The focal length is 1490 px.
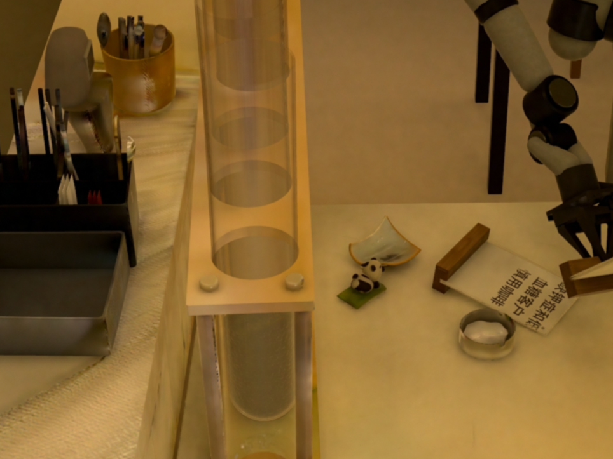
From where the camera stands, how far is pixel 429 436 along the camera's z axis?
2051 mm

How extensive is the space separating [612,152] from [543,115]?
1.301ft

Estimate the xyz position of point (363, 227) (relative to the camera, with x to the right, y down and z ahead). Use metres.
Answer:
(0.093, -0.003, 2.438)

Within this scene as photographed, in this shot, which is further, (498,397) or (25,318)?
(498,397)

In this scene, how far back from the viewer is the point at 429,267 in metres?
2.350

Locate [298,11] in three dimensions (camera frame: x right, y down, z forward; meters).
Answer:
(-0.012, -0.320, 2.194)

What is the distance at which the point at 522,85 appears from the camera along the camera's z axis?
7.139 feet

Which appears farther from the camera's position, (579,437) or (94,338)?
(579,437)

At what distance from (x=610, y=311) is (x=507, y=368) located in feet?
0.684

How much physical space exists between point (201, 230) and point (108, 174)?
0.326m

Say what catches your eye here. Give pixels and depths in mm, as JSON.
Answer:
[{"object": "brown rimmed ceramic dish", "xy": [386, 234], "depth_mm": 2384}, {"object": "round steel ashtray", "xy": [481, 336], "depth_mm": 2203}, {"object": "white paper sign", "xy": [510, 279], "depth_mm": 2291}, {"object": "dark grey oval utensil", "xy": [106, 25], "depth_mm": 2238}, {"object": "wooden rack", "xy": [262, 235], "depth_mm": 1657}, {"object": "dark grey tray", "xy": [53, 306], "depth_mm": 1929}]

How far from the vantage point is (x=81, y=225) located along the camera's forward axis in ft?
6.418

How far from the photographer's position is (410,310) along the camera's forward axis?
2.267 m

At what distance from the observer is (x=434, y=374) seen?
2.150 m

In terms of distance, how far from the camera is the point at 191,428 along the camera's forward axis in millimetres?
2075

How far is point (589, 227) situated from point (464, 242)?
0.889 feet

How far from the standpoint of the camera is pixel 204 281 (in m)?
1.678

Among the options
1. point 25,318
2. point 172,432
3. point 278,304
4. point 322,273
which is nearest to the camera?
point 278,304
